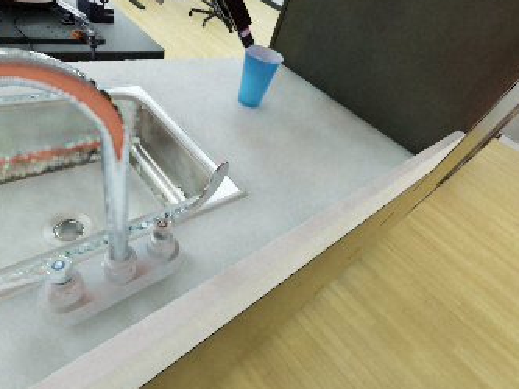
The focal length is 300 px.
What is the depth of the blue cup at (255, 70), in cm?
66.4
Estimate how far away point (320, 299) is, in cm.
141.2
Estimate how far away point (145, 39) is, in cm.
85.3
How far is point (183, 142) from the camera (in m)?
0.534
